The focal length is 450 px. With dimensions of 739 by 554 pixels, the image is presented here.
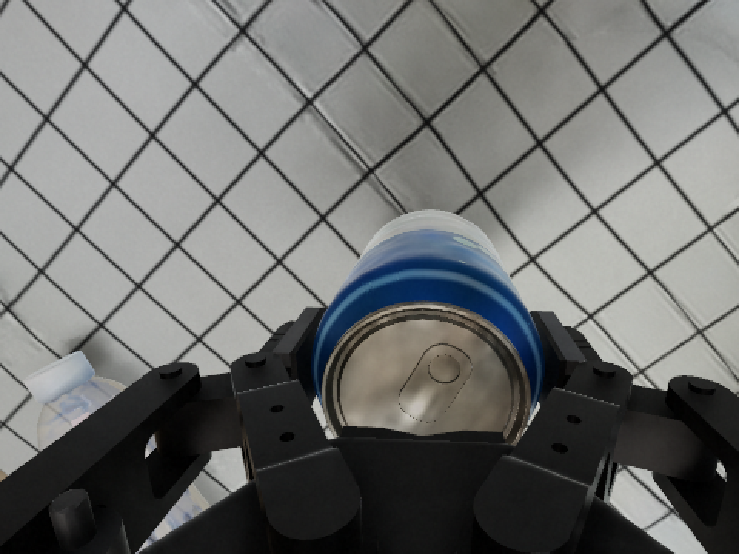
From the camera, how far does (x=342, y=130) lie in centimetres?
24.4

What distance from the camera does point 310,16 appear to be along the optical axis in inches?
9.06

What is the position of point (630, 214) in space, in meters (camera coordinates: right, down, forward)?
(0.141, -0.034, 0.236)

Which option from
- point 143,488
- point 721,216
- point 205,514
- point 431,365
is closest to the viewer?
point 205,514

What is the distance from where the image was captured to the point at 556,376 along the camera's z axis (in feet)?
0.369

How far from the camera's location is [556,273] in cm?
25.1

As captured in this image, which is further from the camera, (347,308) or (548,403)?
(347,308)

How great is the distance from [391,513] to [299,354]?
0.061m

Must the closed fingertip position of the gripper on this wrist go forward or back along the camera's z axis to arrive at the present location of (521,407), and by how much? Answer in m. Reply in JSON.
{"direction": "back", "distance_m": 0.038}

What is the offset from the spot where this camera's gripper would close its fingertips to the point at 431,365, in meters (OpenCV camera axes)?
(-0.004, 0.003, -0.038)

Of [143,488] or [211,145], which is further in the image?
[211,145]

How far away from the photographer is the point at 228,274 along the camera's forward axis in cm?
27.8

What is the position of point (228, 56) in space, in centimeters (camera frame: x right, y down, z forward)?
(-7.3, -11.5, 24.1)

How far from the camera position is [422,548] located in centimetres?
6.1

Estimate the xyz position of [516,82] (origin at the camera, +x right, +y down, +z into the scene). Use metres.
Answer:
(0.075, -0.099, 0.225)

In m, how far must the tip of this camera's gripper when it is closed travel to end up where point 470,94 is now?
0.142

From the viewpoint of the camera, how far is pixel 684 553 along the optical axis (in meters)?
0.294

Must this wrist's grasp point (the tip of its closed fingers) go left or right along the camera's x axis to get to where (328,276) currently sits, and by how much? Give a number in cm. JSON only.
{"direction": "left", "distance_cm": 4.3}

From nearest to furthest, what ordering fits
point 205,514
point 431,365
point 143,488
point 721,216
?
1. point 205,514
2. point 143,488
3. point 431,365
4. point 721,216

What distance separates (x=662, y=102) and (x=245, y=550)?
10.17 inches

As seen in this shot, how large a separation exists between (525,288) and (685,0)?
0.518 feet

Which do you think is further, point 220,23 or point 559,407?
point 220,23

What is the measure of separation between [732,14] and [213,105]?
261 millimetres

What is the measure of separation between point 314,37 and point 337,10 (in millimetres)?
17

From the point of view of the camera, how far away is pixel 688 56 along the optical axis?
0.211 meters

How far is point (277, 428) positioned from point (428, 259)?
6.2 cm

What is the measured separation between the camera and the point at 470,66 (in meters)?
0.226
